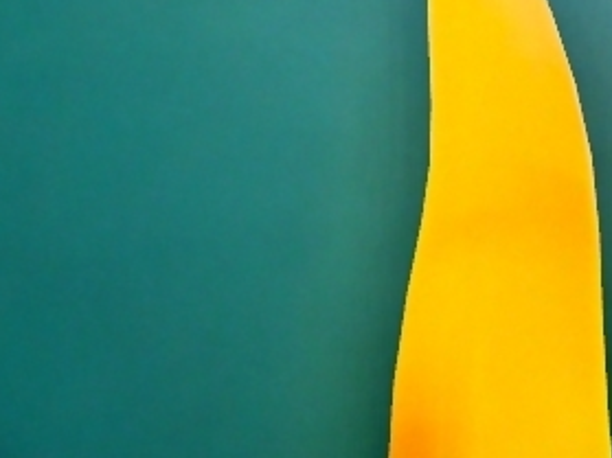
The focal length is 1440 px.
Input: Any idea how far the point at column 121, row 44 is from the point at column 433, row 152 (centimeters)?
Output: Around 3.8 centimeters, point to point.
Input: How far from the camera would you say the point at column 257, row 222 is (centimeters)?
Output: Somewhere near 12.0 centimeters.
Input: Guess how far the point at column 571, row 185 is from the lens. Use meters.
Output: Approximately 0.100 meters.
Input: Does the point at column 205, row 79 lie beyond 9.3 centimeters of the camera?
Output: yep
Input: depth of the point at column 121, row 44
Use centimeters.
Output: The depth is 13.2 centimeters.
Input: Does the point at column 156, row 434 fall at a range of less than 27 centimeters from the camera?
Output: yep
